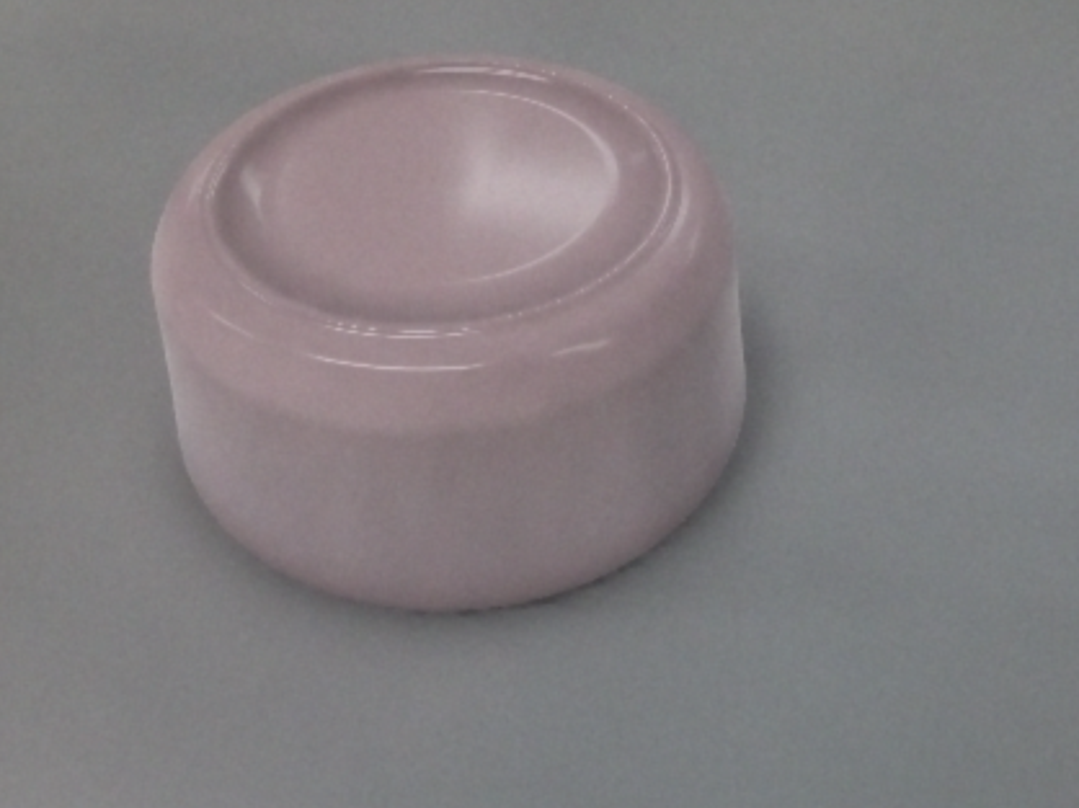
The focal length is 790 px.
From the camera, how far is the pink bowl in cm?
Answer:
10.9 cm
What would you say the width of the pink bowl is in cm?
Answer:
9.1 cm
